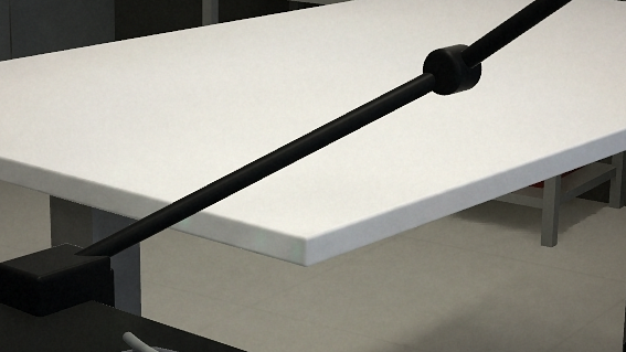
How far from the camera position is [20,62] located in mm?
1822

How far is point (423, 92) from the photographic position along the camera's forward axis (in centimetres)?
113.2

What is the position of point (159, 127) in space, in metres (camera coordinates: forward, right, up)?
(1.512, -0.151, 0.048)

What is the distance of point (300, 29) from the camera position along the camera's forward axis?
6.782 feet

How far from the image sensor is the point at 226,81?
173.1 centimetres

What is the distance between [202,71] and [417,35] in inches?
14.47

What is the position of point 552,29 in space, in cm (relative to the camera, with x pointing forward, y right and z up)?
(209.3, 32.6, 20.0)

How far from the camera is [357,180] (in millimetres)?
1331

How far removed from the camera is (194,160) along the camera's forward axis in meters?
1.390

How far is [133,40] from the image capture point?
6.468ft

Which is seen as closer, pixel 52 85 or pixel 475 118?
pixel 475 118

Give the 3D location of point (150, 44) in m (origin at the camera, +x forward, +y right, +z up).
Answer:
(1.943, -0.205, 0.166)

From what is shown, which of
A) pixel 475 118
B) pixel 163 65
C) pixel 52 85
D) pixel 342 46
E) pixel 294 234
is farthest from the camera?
pixel 342 46

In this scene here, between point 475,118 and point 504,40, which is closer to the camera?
point 504,40

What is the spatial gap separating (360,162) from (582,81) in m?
0.463

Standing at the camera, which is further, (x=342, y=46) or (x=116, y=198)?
(x=342, y=46)

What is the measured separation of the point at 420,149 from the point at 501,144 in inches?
3.29

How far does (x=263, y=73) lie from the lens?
5.827ft

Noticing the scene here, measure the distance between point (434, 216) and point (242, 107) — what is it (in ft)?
1.199

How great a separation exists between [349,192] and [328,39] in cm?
72.9

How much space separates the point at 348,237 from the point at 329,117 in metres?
0.367

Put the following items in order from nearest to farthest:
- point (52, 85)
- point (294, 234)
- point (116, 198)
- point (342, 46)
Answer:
point (294, 234)
point (116, 198)
point (52, 85)
point (342, 46)

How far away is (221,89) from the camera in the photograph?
168.5 centimetres
